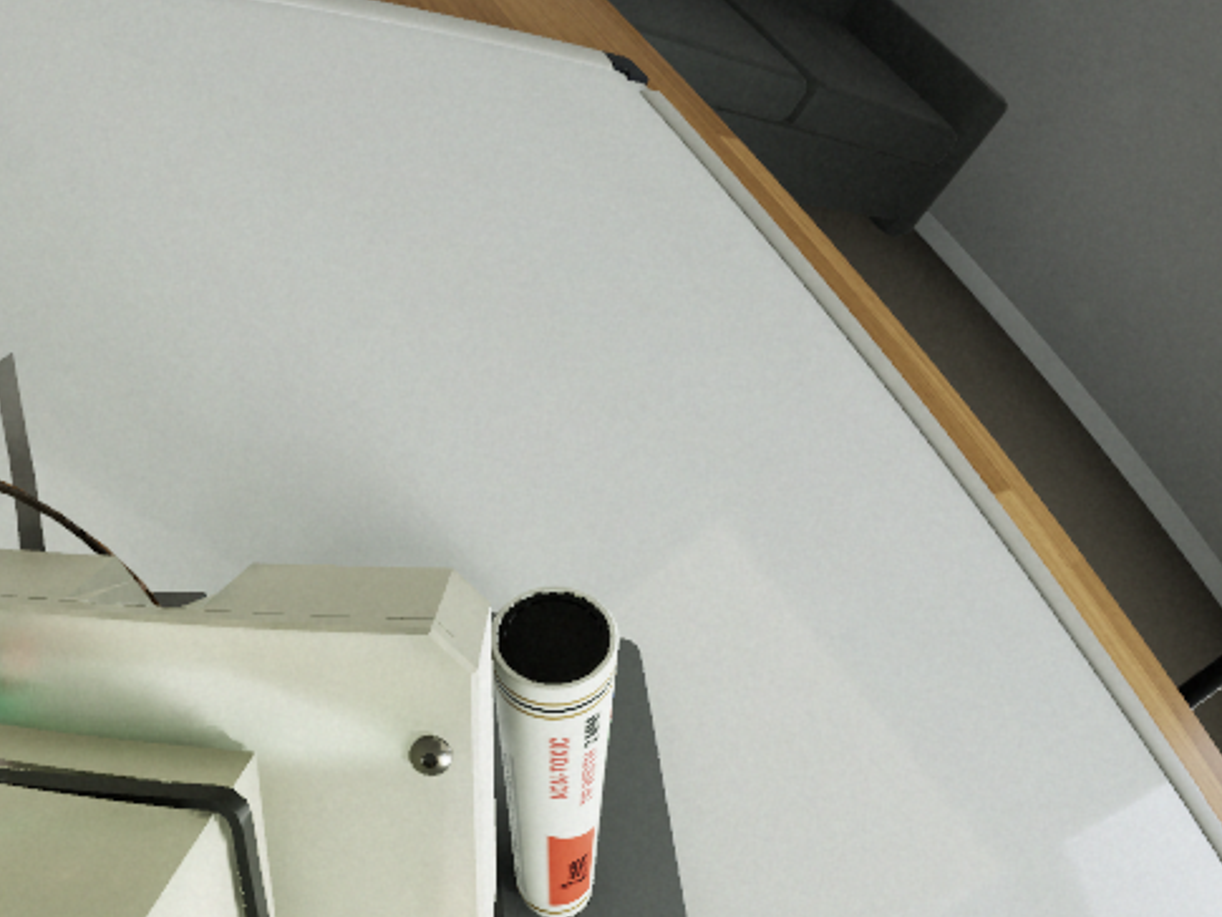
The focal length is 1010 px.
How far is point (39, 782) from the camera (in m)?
0.078
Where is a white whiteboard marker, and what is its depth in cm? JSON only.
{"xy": [568, 706], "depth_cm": 12.8}
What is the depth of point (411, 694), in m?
0.090
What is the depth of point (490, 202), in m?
0.461
